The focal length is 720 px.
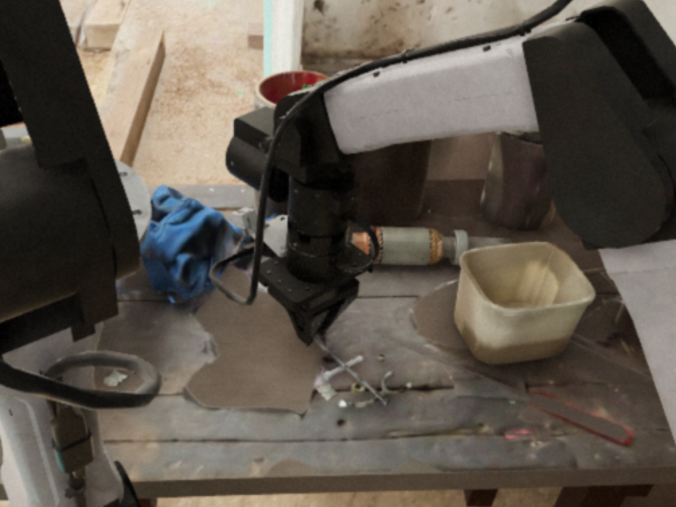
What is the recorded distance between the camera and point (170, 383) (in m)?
0.707

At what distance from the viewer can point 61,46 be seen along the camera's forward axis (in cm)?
25.0

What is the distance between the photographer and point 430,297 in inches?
33.08

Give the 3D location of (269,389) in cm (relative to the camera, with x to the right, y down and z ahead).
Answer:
(-6.9, 13.6, 71.2)

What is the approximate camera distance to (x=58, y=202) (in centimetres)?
25.3

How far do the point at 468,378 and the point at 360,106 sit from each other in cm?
33.8

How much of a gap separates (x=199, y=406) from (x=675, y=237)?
17.73 inches

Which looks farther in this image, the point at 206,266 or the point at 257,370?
the point at 206,266

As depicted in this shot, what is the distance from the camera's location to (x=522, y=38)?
44.2 centimetres

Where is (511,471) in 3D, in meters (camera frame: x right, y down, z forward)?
(0.157, 0.198, 0.659)

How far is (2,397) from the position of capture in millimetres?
295

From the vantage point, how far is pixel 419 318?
81.2 cm

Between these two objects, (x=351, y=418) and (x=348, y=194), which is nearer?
(x=348, y=194)

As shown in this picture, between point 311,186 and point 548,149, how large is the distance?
0.236 metres

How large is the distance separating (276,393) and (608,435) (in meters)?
0.320

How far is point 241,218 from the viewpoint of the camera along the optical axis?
0.716 meters

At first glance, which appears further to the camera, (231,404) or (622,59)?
(231,404)
